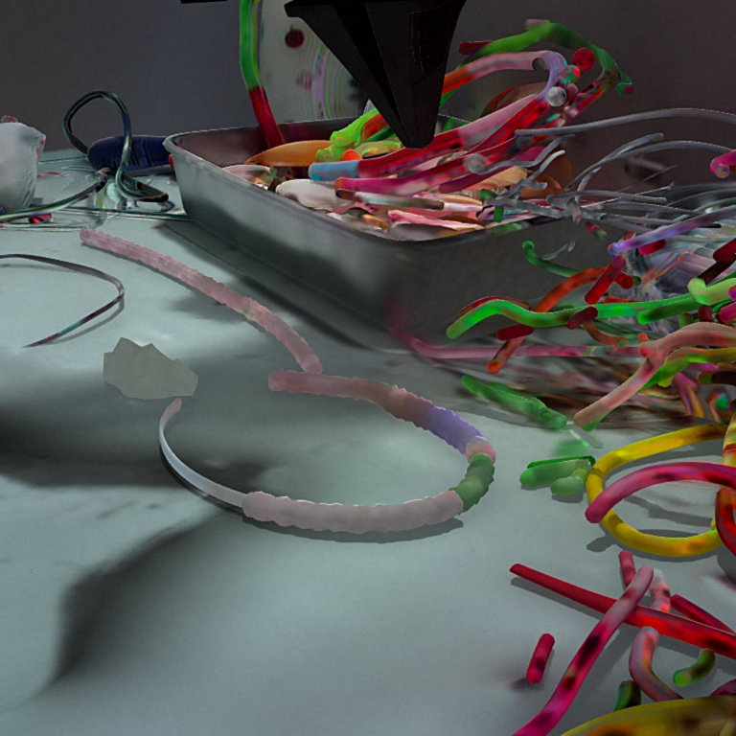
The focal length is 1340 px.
Question: Find the distance between the long curved tube at pixel (x=558, y=93) and the camera.
a) 0.351 m
b) 0.198 m
c) 0.623 m
Answer: c) 0.623 m

Question: Figure out the depth difference between the orange shell at pixel (x=302, y=149) and the closer long pink strip at pixel (x=268, y=324)
a) 0.171 m
b) 0.406 m
c) 0.263 m
Answer: a) 0.171 m

Question: Let me know the depth of the curved pink rod at pixel (x=632, y=486).
a) 0.212 m
b) 0.113 m
c) 0.396 m
d) 0.060 m
Answer: c) 0.396 m

